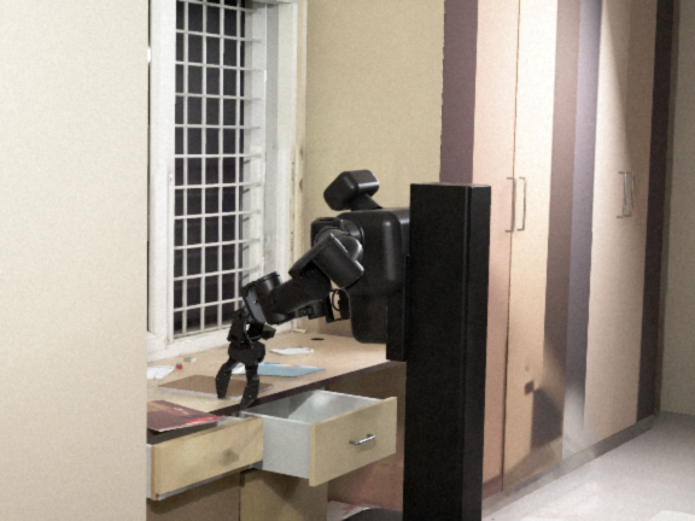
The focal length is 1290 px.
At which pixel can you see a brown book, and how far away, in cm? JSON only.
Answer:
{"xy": [175, 386], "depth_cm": 368.2}

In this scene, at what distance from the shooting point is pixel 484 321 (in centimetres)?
347.9

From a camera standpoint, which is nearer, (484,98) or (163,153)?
(163,153)

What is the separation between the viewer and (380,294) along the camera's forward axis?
11.403 feet

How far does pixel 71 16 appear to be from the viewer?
8.296 ft

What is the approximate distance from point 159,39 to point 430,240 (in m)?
1.191

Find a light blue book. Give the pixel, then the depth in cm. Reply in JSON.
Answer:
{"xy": [267, 370], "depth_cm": 396.3}

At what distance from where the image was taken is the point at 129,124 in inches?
106.08

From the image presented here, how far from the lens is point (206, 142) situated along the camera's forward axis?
184.73 inches

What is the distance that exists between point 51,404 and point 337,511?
2.201m

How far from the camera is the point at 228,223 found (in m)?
4.839

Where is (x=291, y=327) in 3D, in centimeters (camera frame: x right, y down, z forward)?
(-20.7, 24.7, 475.4)

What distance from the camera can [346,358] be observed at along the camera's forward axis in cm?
423.7

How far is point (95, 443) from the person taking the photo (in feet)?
8.783

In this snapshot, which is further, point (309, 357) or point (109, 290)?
point (309, 357)

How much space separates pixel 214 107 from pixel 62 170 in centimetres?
221.1

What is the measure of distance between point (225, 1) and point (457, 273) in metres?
1.823

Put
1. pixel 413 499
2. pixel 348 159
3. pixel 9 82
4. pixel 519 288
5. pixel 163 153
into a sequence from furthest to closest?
pixel 519 288, pixel 348 159, pixel 163 153, pixel 413 499, pixel 9 82

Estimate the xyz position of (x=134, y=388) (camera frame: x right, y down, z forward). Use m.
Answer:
(-0.457, 0.276, 2.768)

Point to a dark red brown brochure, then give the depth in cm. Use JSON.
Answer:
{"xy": [159, 421], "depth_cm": 327.8}
